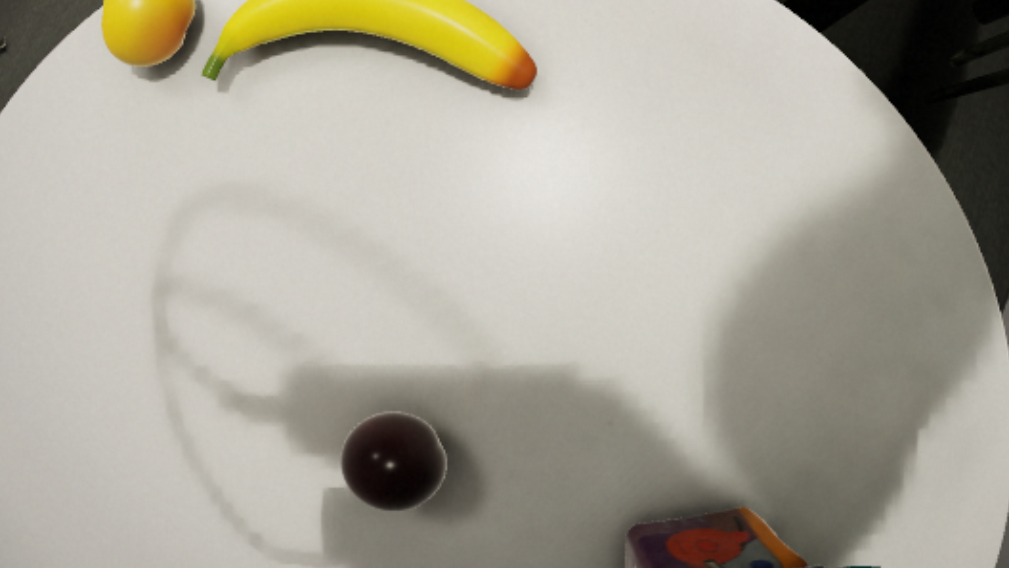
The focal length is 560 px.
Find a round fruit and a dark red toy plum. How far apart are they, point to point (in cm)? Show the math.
Round fruit: at (142, 37), depth ≈ 24.5 cm
Dark red toy plum: at (392, 467), depth ≈ 25.0 cm
Offset across the image ≈ 26.8 cm
Depth offset = 25.0 - 24.5 = 0.5 cm
Straight-line distance = √(offset across the image² + depth offset²) = √(26.8² + 0.5²) = 26.8 cm
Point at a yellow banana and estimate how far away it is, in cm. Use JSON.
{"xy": [354, 2], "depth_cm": 25.2}
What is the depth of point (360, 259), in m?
0.294
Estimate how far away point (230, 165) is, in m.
0.292
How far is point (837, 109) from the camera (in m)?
0.282
